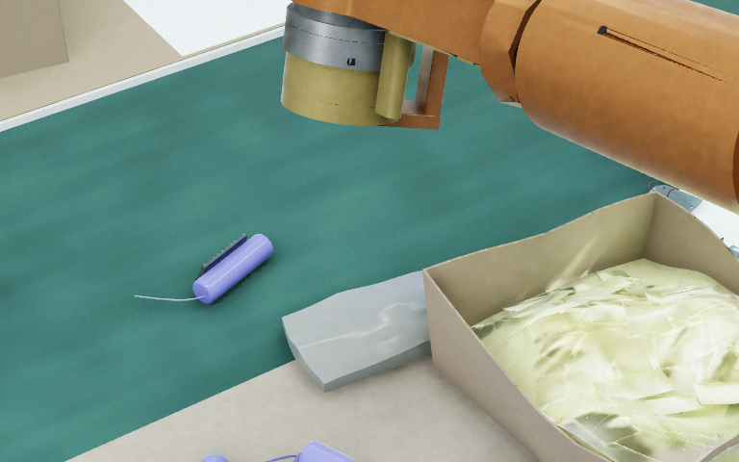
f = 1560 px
range to the brown cardboard box seen at column 598, row 236: 39.8 in
camera range to the purple-blue cylinder seen at column 218, row 280: 41.7 in
dist the strip seen at column 635, row 383 to pixel column 258, row 211: 14.6 in
how much farther the strip seen at column 635, row 383 is than pixel column 623, row 149: 11.9 in
